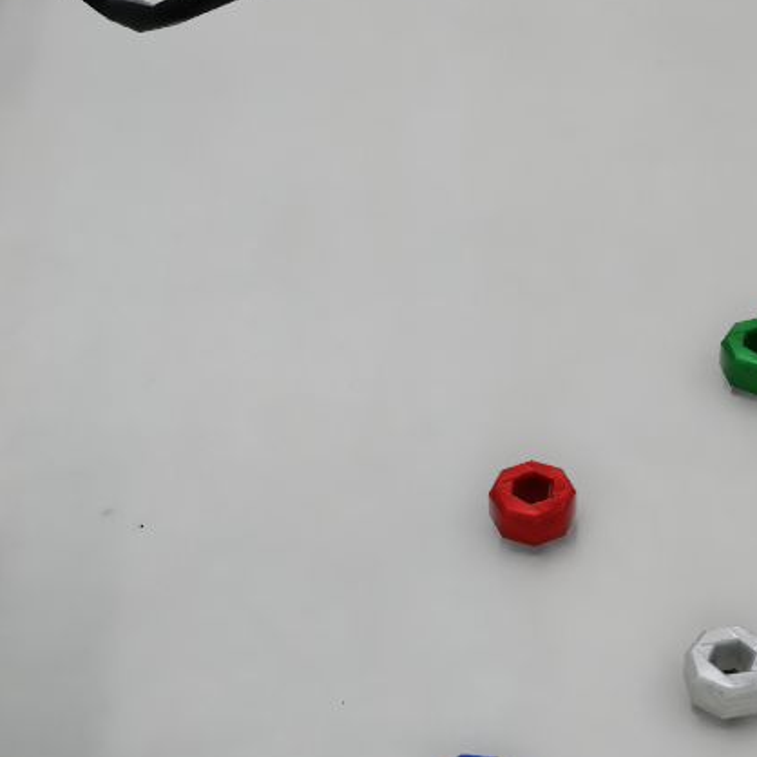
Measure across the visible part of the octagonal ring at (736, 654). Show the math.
Physical size ≈ 1.9 cm
Opposite edges: (723, 626), (737, 717)
Size in pixels = √((737 − 723)² + (717 − 626)²) = 92 px
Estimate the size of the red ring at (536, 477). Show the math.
Physical size ≈ 2.0 cm
Opposite edges: (489, 492), (575, 514)
Size in pixels = √((575 − 489)² + (514 − 492)²) = 89 px
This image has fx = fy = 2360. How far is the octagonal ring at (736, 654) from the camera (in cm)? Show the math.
Depth = focal length × physical size / size in pixels = 2360 × 1.9 / 92 = 48.7 cm
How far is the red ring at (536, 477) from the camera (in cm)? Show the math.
Depth = focal length × physical size / size in pixels = 2360 × 2.0 / 89 = 53.0 cm
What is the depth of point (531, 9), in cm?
65.5
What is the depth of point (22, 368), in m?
0.567
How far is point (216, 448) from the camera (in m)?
0.546
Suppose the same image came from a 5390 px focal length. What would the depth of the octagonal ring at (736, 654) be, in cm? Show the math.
Depth = focal length × physical size / size in pixels = 5390 × 1.9 / 92 = 111.3 cm
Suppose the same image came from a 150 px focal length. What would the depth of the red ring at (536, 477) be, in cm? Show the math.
Depth = focal length × physical size / size in pixels = 150 × 2.0 / 89 = 3.4 cm
